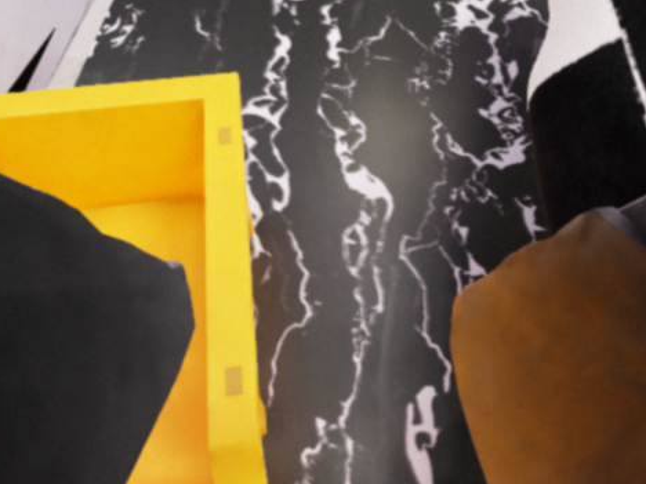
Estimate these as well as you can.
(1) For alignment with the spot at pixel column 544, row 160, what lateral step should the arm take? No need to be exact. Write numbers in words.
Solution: seven centimetres to the right
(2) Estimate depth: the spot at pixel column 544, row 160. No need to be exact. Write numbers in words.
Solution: seventeen centimetres
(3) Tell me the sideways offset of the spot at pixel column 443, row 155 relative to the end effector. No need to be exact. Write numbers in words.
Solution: six centimetres to the right
